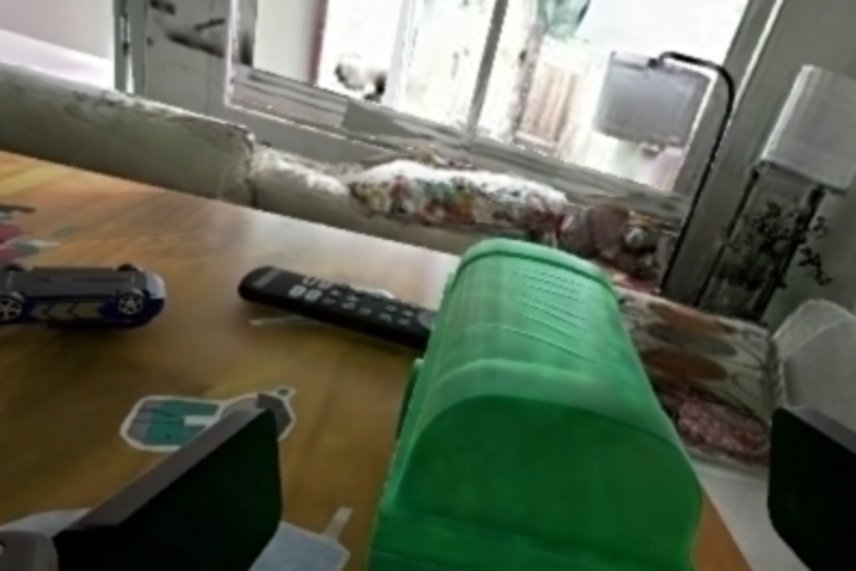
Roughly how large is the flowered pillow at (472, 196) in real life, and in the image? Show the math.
Physical size ≈ 65.4 cm
Endpoints: (333, 173), (564, 212)
Size in the image = √((564 − 333)² + (212 − 173)²) = 234 px
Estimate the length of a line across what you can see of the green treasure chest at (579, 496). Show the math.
Physical size ≈ 7.4 cm
Endpoints: (391, 460), (700, 520)
Size in the image = √((700 − 391)² + (520 − 460)²) = 315 px
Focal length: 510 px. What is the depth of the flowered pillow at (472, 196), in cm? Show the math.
Distance from the camera = focal length × physical size / size in the image = 510 × 65.4 / 234 = 142.5 cm
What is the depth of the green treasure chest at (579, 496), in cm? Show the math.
Distance from the camera = focal length × physical size / size in the image = 510 × 7.4 / 315 = 12.0 cm
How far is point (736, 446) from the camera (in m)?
1.184
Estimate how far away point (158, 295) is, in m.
0.245
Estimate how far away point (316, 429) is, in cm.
22.3
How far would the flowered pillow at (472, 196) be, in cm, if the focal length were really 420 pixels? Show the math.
Distance from the camera = focal length × physical size / size in the image = 420 × 65.4 / 234 = 117.4 cm
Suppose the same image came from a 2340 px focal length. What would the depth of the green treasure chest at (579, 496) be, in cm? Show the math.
Distance from the camera = focal length × physical size / size in the image = 2340 × 7.4 / 315 = 55.0 cm
